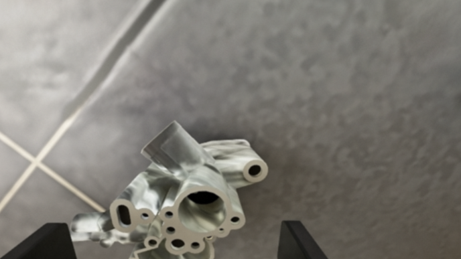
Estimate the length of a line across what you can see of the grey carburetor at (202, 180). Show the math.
Actual size ≈ 11.3 cm
Endpoints: (132, 250), (244, 139)
Size in the image = √((244 − 132)² + (250 − 139)²) = 158 px
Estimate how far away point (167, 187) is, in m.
0.103
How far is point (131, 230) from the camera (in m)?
0.084
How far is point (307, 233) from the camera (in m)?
0.061
